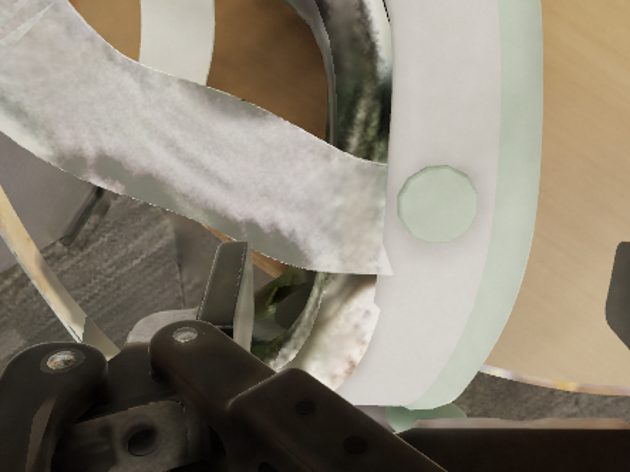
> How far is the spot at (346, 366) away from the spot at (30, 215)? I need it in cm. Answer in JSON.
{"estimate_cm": 58.2}
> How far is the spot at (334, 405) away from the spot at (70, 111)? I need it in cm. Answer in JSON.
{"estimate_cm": 13.1}
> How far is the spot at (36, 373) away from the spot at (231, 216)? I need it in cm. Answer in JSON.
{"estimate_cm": 9.3}
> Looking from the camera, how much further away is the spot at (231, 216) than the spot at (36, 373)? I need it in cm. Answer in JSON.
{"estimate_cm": 8.7}
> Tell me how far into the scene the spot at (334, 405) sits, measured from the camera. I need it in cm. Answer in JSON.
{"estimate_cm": 8.2}
